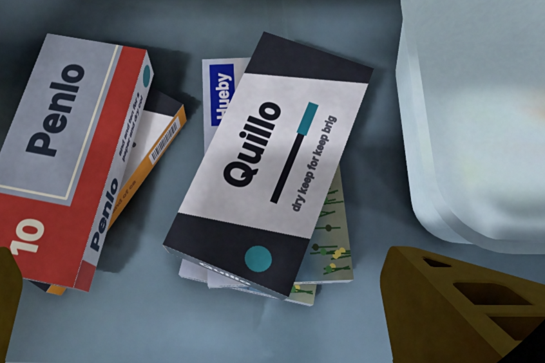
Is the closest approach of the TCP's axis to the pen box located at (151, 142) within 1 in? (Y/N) N
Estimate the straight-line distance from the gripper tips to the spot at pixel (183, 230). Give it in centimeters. 11.6
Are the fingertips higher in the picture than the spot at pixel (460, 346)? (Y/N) Y
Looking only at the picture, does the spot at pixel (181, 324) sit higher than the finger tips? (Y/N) N
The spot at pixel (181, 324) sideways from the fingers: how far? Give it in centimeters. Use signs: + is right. -2.3
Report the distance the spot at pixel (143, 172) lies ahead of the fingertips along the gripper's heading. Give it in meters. 0.159
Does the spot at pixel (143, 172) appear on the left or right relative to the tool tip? left
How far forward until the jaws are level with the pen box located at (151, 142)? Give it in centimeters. 16.5
